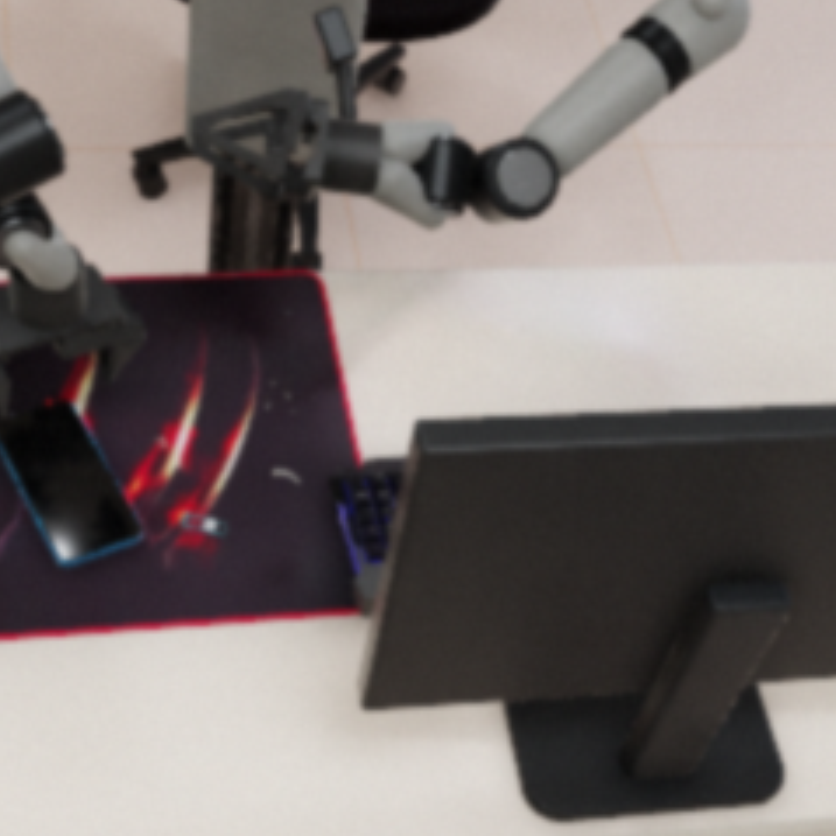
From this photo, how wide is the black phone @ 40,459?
Approximately 0.08 meters.
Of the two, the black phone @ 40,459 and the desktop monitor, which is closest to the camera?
That's the desktop monitor.
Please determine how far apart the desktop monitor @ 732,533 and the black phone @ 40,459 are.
~0.63 meters
